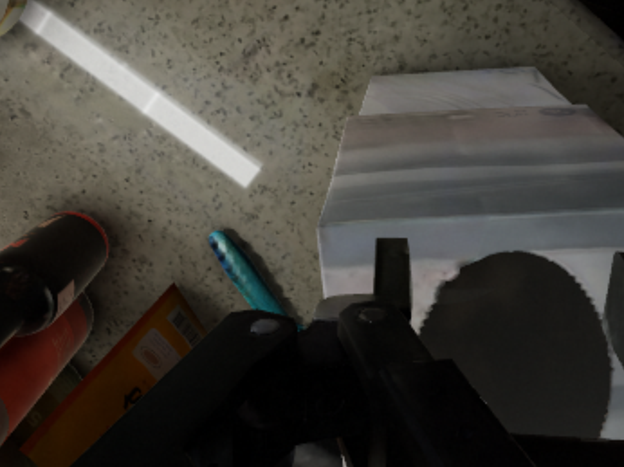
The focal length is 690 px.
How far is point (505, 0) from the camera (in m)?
0.42
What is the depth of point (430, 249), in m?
0.20
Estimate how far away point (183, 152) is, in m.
0.46
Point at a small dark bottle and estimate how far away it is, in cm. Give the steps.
Location: (9, 305)
Edge pixels: (3, 247), (66, 309)
Apparent span = sqrt((66 - 3)^2 + (309 - 247)^2) = 88 px
Actual span: about 5.2 cm
Depth = focal length * actual span / apparent span = 690 * 5.2 / 88 = 40.8 cm
